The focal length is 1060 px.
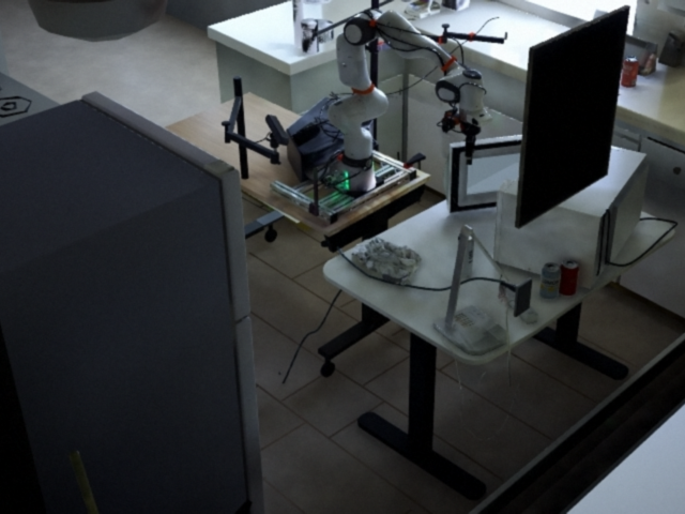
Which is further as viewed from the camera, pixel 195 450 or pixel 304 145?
pixel 304 145

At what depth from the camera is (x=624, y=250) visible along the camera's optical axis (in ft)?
12.90

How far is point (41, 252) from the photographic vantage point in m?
2.56

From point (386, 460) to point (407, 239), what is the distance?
86.2cm

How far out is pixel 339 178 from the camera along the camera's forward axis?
13.959 ft

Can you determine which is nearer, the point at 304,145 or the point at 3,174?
the point at 3,174

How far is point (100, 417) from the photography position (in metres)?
2.89

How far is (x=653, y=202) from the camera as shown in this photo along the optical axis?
455.1 cm

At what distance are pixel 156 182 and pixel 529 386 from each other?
86.15 inches

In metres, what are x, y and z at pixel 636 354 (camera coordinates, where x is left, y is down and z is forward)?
(-1.285, 0.429, 4.599)

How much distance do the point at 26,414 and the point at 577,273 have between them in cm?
189.8

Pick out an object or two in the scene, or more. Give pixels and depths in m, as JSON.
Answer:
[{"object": "pale blue can", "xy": [552, 285], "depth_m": 3.632}, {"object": "red soda can", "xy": [630, 70], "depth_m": 4.594}, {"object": "white cloth", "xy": [389, 254], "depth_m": 3.807}]

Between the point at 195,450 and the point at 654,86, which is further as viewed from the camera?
the point at 654,86

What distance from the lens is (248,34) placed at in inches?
205.64

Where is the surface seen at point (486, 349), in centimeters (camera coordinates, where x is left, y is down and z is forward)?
(-46.8, 30.1, 342.8)

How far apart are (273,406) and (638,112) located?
1960 mm

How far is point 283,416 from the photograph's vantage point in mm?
4315

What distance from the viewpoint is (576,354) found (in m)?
4.57
